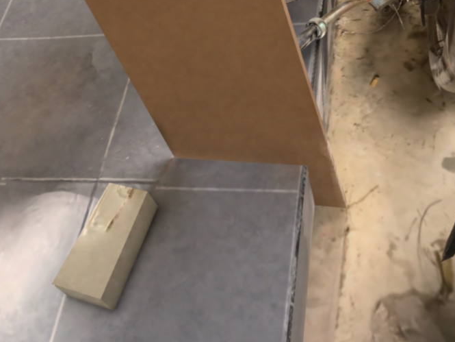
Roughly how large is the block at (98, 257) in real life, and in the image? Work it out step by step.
Physical size ≈ 22.1 cm
Opposite edges: (81, 300), (129, 187)
Size in the image = √((129 - 81)² + (300 - 187)²) = 123 px
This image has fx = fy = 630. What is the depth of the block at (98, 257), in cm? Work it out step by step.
Distance = focal length · physical size / size in the image = 630 · 22.1 / 123 = 113.2 cm
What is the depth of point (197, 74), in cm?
101.4
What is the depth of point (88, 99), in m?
1.433
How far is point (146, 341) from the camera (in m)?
1.080
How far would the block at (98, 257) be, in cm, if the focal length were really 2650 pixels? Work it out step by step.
Distance = focal length · physical size / size in the image = 2650 · 22.1 / 123 = 476.1 cm
